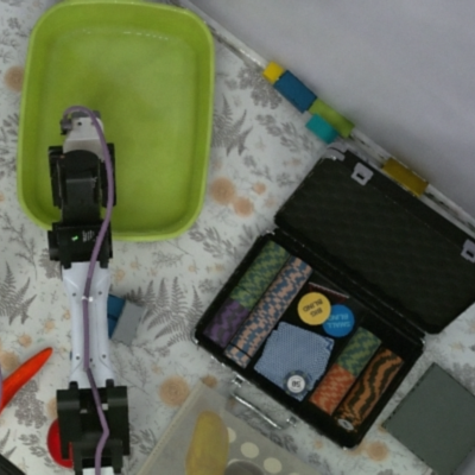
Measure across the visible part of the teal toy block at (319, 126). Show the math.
True span ~ 4.9 cm
Edge pixels: (310, 119), (334, 140)
Span in pixels = sqrt((334 - 310)**2 + (140 - 119)**2) = 32 px
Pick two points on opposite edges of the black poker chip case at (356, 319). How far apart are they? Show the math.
True span ~ 30.6 cm
Edge pixels: (254, 241), (415, 363)
Span in pixels = sqrt((415 - 254)**2 + (363 - 241)**2) = 202 px
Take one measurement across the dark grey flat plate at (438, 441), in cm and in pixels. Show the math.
True span ~ 12.7 cm
Edge pixels: (407, 394), (472, 448)
Span in pixels = sqrt((472 - 407)**2 + (448 - 394)**2) = 85 px
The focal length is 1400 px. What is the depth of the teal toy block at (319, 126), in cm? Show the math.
Distance = focal length * true span / span in pixels = 1400 * 4.9 / 32 = 214.4 cm
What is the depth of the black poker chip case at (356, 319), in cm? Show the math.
Distance = focal length * true span / span in pixels = 1400 * 30.6 / 202 = 212.1 cm
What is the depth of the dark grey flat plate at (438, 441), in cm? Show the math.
Distance = focal length * true span / span in pixels = 1400 * 12.7 / 85 = 209.2 cm
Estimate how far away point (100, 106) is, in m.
2.150
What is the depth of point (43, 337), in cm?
212.1
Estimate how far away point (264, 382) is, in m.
2.118
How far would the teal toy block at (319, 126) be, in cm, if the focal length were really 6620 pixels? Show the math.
Distance = focal length * true span / span in pixels = 6620 * 4.9 / 32 = 1013.7 cm
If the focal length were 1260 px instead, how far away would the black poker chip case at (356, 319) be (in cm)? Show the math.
Distance = focal length * true span / span in pixels = 1260 * 30.6 / 202 = 190.9 cm
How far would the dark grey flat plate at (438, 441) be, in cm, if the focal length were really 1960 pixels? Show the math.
Distance = focal length * true span / span in pixels = 1960 * 12.7 / 85 = 292.8 cm
